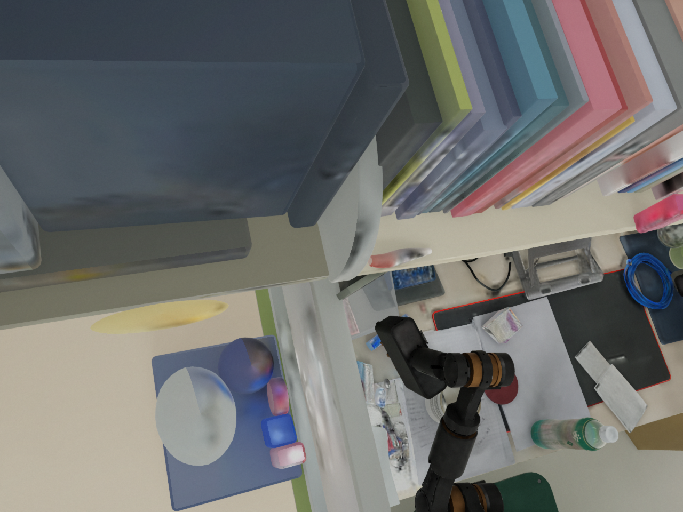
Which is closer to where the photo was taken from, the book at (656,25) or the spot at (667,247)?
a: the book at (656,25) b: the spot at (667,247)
a
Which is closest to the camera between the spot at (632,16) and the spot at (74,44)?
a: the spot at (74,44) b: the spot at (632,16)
a
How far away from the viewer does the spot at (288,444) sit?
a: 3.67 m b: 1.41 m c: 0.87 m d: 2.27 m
c
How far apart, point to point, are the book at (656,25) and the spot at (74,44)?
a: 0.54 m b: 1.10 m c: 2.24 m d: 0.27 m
a
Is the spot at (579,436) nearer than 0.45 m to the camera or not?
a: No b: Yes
a
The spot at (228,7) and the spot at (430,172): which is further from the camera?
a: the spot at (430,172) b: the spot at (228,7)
a
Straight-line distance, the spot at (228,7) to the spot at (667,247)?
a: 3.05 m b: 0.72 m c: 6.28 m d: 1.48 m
d
